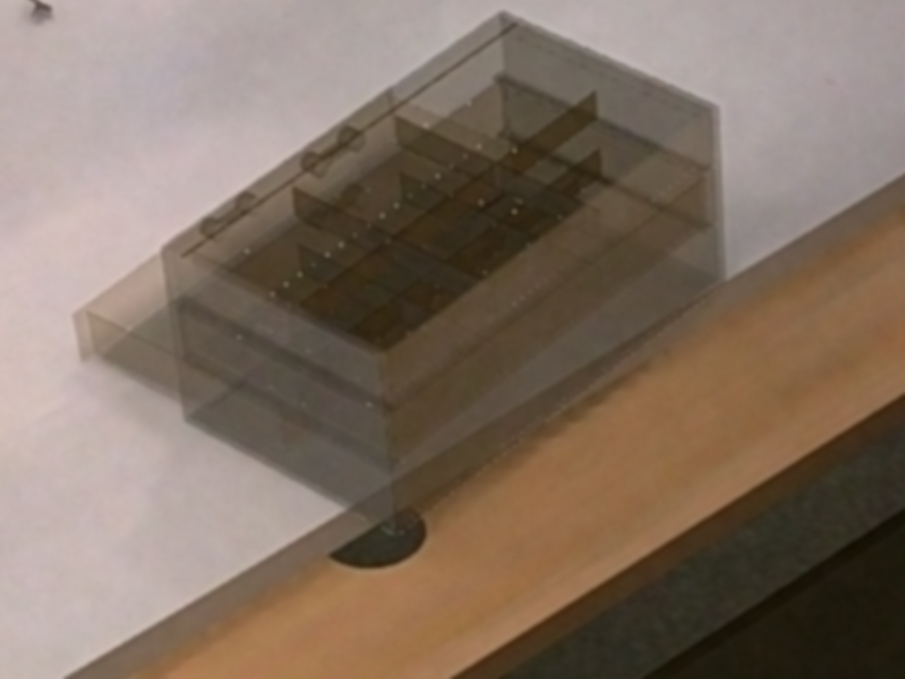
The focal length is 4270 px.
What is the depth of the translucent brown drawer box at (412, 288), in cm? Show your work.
True span ≈ 26.7 cm
Endpoints: (216, 438), (676, 88)
Apparent span = √((676 − 216)² + (438 − 88)²) = 578 px
Distance = focal length × true span / apparent span = 4270 × 26.7 / 578 = 197.2 cm
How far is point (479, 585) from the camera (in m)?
1.894
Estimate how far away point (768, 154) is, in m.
2.095
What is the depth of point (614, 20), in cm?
220.7
